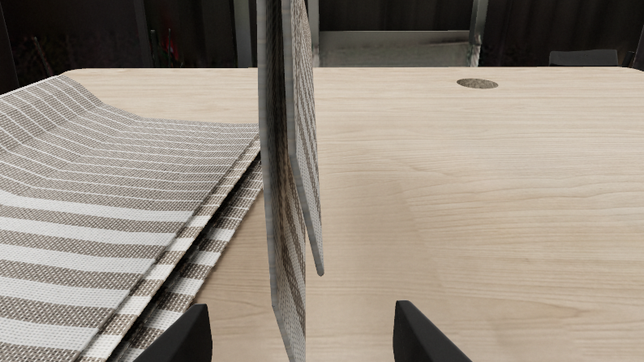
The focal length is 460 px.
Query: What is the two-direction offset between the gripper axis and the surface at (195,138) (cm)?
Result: 9.0 left / 6.5 down
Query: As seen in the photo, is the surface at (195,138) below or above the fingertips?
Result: above
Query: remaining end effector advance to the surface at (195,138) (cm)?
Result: 26.6
